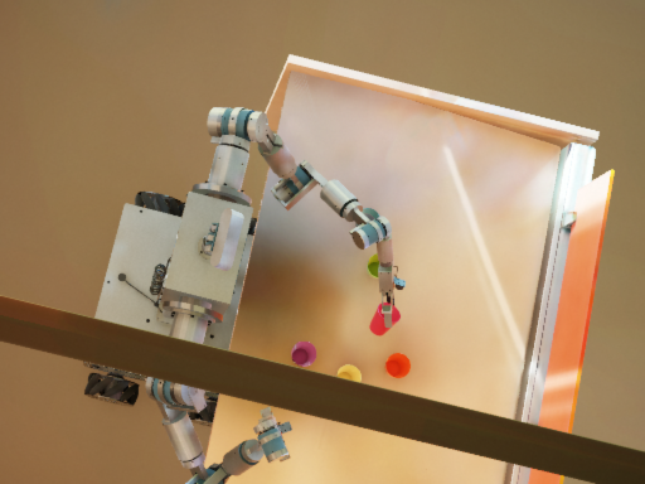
> which is nearer, the red plastic cup near (397, 361) or the spot at pixel (271, 427)
Reply in plain English.
Between the red plastic cup near (397, 361) and the spot at pixel (271, 427), the lens is nearest to the spot at pixel (271, 427).
> Which lies at the greater depth: the spot at pixel (192, 337) or the purple plastic cup near (301, 358)? Reply in plain English.
Between the spot at pixel (192, 337) and the purple plastic cup near (301, 358), the object deeper in the scene is the purple plastic cup near (301, 358).
> Depth estimate for the pink plastic cup near (377, 322), please. Reply in plain English.
The distance between the lens and the pink plastic cup near (377, 322) is 14.4 ft.
> What's the straight distance from the spot at pixel (271, 427) over to the pink plastic cup near (377, 322)? Reply in plain English.
In the real scene, the spot at pixel (271, 427) and the pink plastic cup near (377, 322) are separated by 2.2 ft, point to point.
> Which lies at a shorter distance from the camera: the spot at pixel (126, 221) or the spot at pixel (158, 388)? Reply in plain English.
Looking at the spot at pixel (126, 221) and the spot at pixel (158, 388), what sits nearer the lens is the spot at pixel (158, 388).
> Which object, the spot at pixel (272, 450) or the spot at pixel (394, 353), has more distance to the camera? Reply in plain English.
Ranking the spot at pixel (272, 450) and the spot at pixel (394, 353) by depth, the farther comes out as the spot at pixel (394, 353).
> i need the depth for the spot at pixel (378, 314)
Reply in plain English.
From the viewpoint of this photo, the spot at pixel (378, 314) is 14.3 ft away.
> Could you work out the distance between the spot at pixel (272, 450) and the spot at pixel (394, 353)? Reply in plain English.
As the crow flies, the spot at pixel (272, 450) to the spot at pixel (394, 353) is 2.4 ft.
